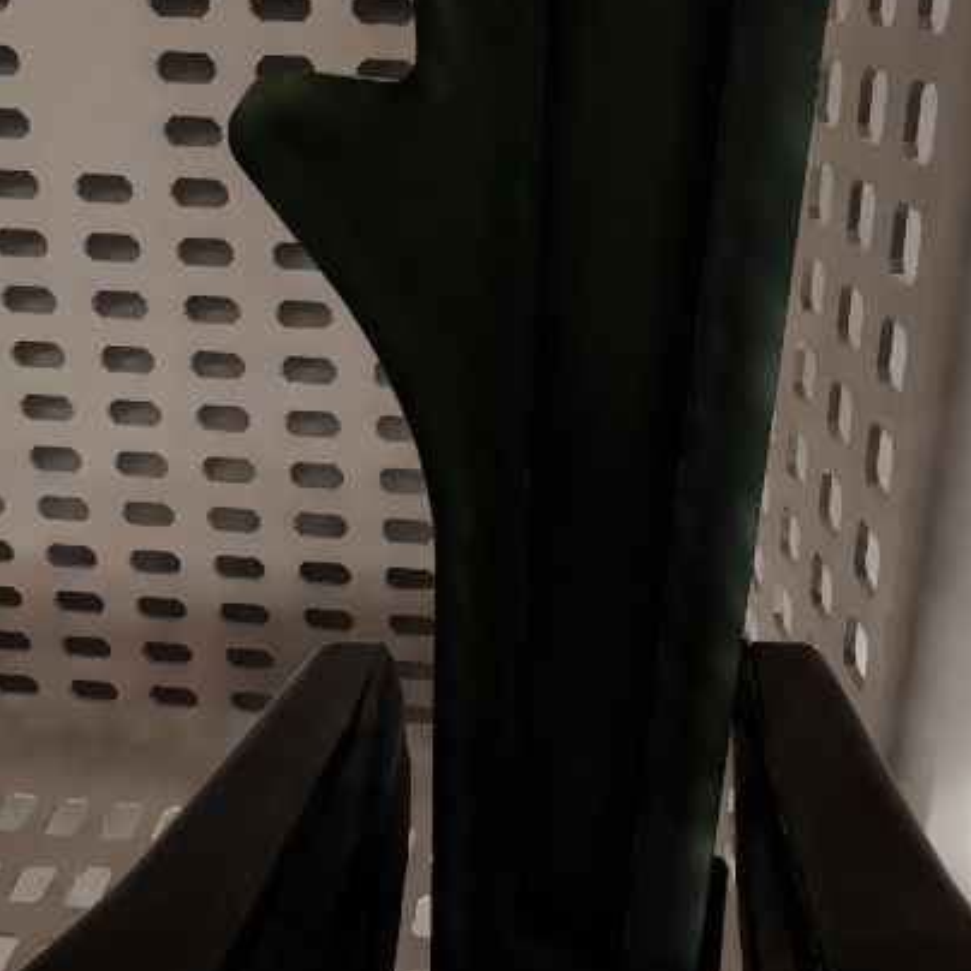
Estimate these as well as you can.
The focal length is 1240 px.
[INFO] claw tip to the white plastic basket located at (75, 121) distance: 15 cm.
